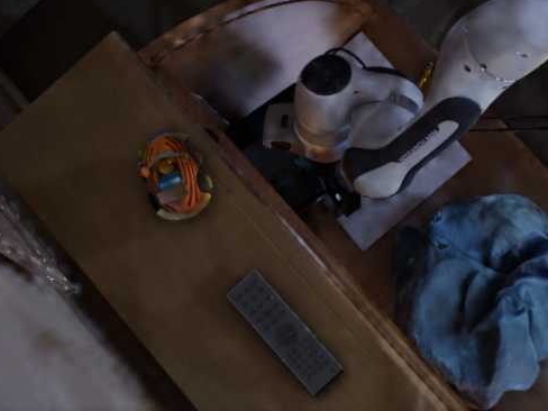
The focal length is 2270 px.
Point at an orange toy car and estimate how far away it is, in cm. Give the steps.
Location: (175, 189)
Edges: (159, 134), (189, 216)
Apparent size = √((189 - 159)² + (216 - 134)²) = 87 px
Actual size ≈ 12.0 cm
Distance from the camera = focal length × actual size / apparent size = 2270 × 12.0 / 87 = 313.1 cm
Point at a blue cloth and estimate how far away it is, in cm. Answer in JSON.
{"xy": [533, 299], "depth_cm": 319.3}
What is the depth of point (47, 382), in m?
2.47
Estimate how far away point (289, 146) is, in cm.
323.8
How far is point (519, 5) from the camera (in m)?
2.88
